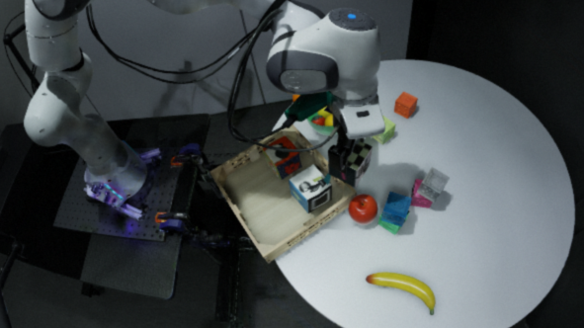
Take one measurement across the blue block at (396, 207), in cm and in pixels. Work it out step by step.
Physical span ~ 7.4 cm
Edges: (391, 224), (401, 194)
Span in pixels = sqrt((401 - 391)**2 + (224 - 194)**2) = 32 px
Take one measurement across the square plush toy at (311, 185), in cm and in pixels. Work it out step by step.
Physical span ~ 10.3 cm
Edges: (302, 170), (323, 204)
Span in pixels = sqrt((323 - 302)**2 + (204 - 170)**2) = 40 px
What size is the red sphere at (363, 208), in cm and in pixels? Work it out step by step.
Physical span ~ 7.4 cm
Edges: (352, 220), (374, 198)
Span in pixels = sqrt((374 - 352)**2 + (220 - 198)**2) = 31 px
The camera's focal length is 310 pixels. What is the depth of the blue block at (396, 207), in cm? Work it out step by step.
Depth = focal length * physical span / span in pixels = 310 * 7.4 / 32 = 71.7 cm
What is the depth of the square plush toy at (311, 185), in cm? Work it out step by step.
Depth = focal length * physical span / span in pixels = 310 * 10.3 / 40 = 79.8 cm
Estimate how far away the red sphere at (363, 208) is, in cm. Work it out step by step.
Depth = focal length * physical span / span in pixels = 310 * 7.4 / 31 = 74.0 cm
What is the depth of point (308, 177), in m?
0.77
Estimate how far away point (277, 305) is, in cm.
127.0
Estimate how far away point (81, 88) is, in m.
0.53
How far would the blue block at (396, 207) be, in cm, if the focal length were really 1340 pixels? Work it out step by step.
Depth = focal length * physical span / span in pixels = 1340 * 7.4 / 32 = 309.9 cm
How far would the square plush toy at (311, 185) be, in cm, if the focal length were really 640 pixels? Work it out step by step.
Depth = focal length * physical span / span in pixels = 640 * 10.3 / 40 = 164.8 cm
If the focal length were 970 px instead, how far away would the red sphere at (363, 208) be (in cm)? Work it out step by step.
Depth = focal length * physical span / span in pixels = 970 * 7.4 / 31 = 231.5 cm
